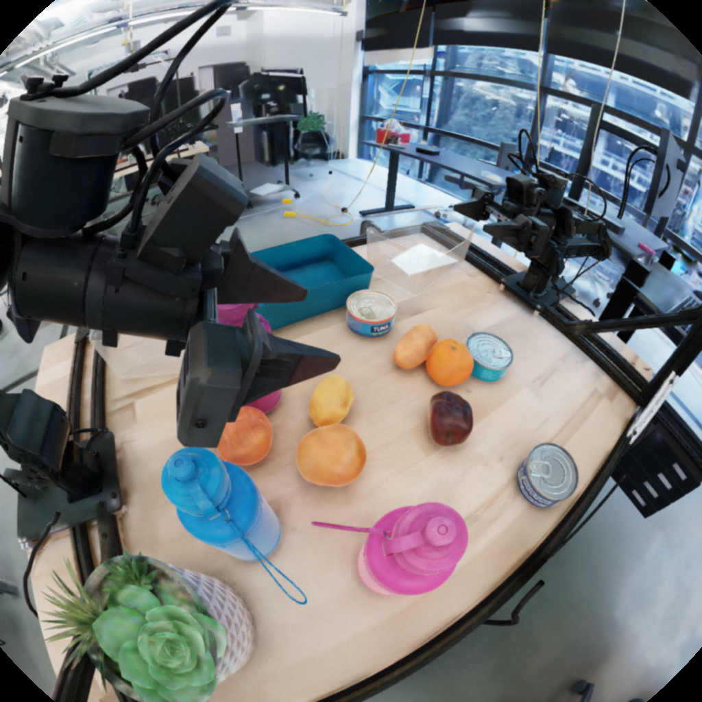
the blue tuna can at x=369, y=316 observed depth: 513 mm.
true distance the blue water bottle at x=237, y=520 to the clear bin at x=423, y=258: 505 mm.
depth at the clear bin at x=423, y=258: 551 mm.
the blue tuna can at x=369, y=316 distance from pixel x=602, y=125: 1067 mm.
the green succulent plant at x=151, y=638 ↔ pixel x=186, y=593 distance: 56 mm.
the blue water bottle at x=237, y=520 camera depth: 201 mm.
